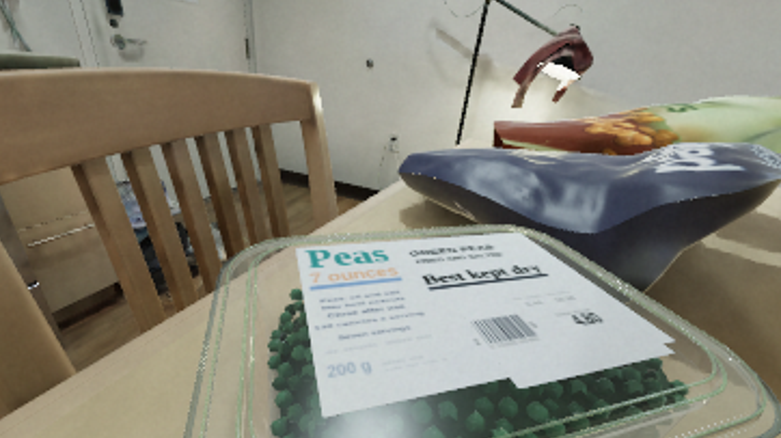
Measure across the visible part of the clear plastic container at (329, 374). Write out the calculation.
True size ≈ 17.9 cm
Opposite edges: (194, 381), (763, 381)
Size in the image = 763 − 194 = 569 px
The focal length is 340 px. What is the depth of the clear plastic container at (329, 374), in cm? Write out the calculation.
Depth = focal length × true size ÷ size in the image = 340 × 17.9 ÷ 569 = 10.7 cm
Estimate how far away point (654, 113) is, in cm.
42.9
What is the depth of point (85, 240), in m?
1.127
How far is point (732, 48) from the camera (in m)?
1.445
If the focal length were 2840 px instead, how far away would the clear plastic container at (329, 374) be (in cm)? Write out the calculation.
Depth = focal length × true size ÷ size in the image = 2840 × 17.9 ÷ 569 = 89.3 cm
